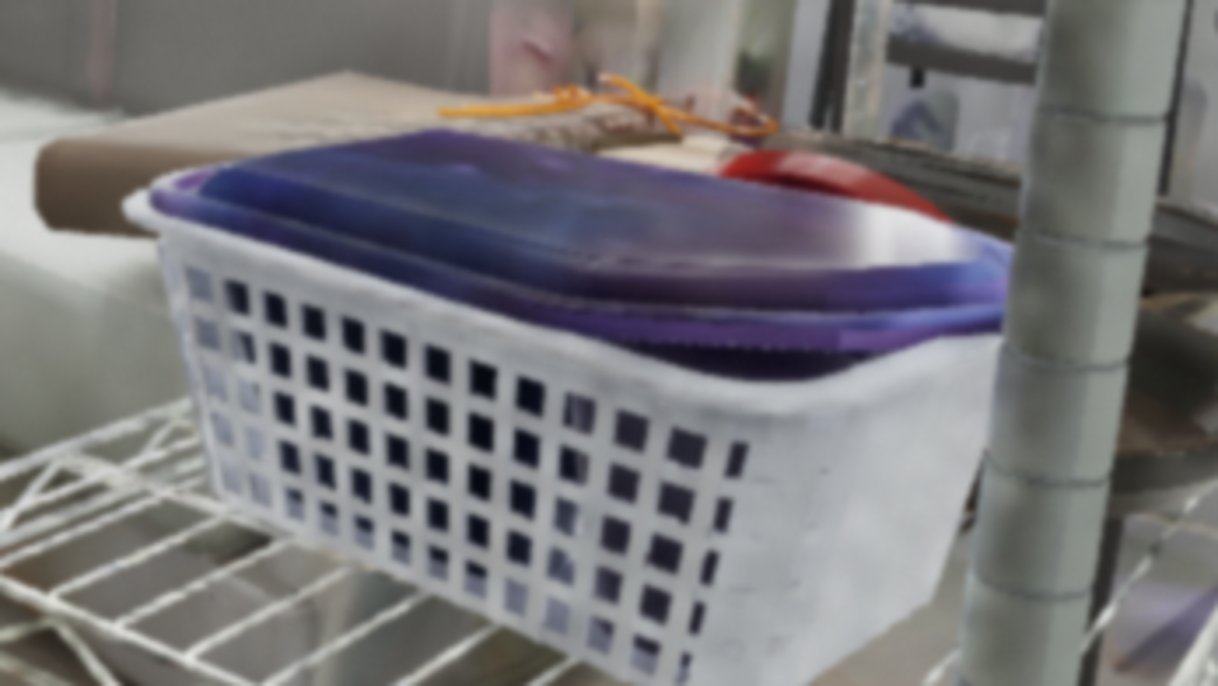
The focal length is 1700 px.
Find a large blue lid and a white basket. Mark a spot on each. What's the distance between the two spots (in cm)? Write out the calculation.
Large blue lid: pixel (379, 222), depth: about 53.7 cm
White basket: pixel (862, 547), depth: about 49.3 cm
Offset across the image: about 17.0 cm
Depth offset = 53.7 - 49.3 = 4.4 cm
Total distance = sqrt(offset across the image^2 + depth offset^2) = sqrt(17.0^2 + 4.4^2) = 17.6 cm
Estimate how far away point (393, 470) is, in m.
0.54
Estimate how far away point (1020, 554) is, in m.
0.36
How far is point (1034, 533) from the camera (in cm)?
35.4
